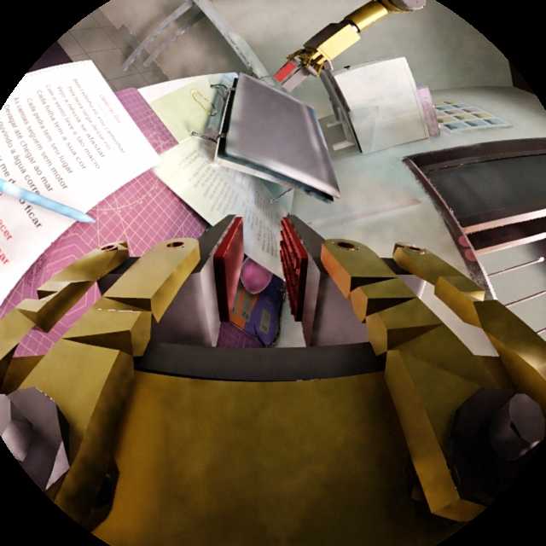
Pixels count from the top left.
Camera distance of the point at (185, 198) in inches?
Estimated at 10.0 inches.
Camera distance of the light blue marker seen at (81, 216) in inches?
Estimated at 5.1 inches.
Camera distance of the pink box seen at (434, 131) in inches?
Estimated at 19.9 inches.
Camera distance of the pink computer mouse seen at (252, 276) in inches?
Estimated at 12.8 inches.
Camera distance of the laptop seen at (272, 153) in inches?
Estimated at 13.3 inches.
